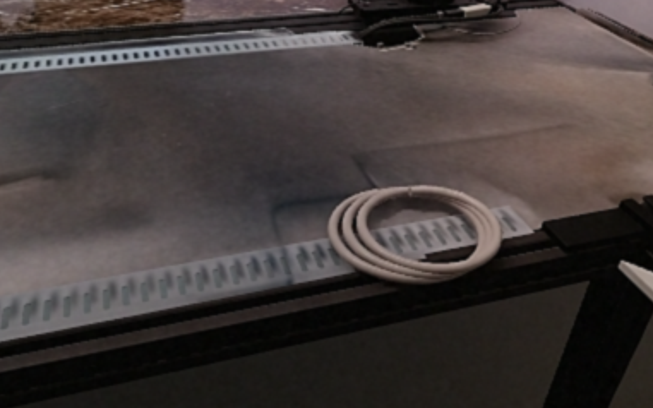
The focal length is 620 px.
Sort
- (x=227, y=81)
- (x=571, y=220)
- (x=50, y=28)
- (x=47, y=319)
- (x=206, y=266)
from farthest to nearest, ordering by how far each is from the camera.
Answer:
(x=50, y=28)
(x=227, y=81)
(x=571, y=220)
(x=206, y=266)
(x=47, y=319)

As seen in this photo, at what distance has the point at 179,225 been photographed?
43.2 cm

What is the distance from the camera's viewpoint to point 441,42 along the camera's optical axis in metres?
0.736

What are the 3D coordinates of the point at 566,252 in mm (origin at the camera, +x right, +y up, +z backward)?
(161, -33, -417)

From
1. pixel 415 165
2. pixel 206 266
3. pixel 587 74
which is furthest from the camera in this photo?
pixel 587 74

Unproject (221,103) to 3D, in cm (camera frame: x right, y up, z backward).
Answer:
(-9.8, 9.4, -58.7)

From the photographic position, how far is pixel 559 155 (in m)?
0.527

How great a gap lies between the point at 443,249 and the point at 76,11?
613mm

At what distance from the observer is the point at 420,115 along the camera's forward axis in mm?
579

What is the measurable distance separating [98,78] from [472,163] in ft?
1.238

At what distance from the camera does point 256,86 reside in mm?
620

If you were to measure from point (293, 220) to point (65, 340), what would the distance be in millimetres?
166

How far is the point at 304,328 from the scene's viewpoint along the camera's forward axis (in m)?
0.384

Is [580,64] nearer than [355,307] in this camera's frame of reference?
No

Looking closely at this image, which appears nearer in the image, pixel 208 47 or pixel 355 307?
pixel 355 307

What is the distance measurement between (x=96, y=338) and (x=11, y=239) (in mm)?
111

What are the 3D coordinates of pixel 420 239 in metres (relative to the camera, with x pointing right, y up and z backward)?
(0.065, -0.024, -0.426)

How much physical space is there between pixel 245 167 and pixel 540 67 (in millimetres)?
371

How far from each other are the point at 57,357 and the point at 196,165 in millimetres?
203

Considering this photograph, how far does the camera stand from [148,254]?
40.5 centimetres

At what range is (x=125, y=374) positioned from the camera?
1.157 feet

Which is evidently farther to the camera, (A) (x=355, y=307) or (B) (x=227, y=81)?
(B) (x=227, y=81)

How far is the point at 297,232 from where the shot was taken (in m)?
0.429
